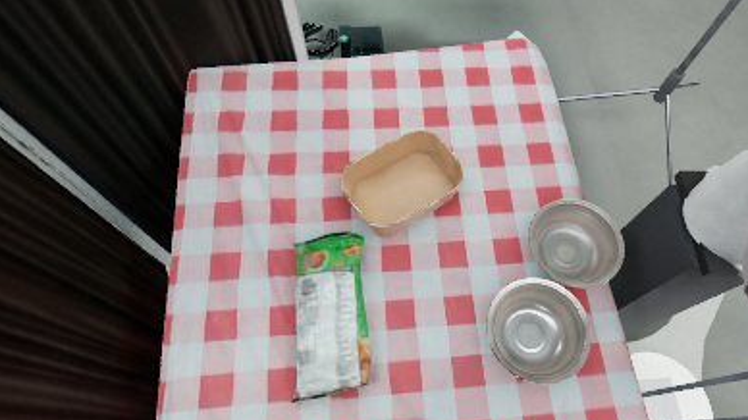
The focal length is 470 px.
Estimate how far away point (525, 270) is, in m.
0.664
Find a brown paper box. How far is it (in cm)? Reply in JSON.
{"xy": [380, 193], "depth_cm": 69.3}
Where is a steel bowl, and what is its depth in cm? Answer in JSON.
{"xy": [594, 257], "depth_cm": 67.5}
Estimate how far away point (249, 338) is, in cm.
59.8
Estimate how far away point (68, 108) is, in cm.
70.9
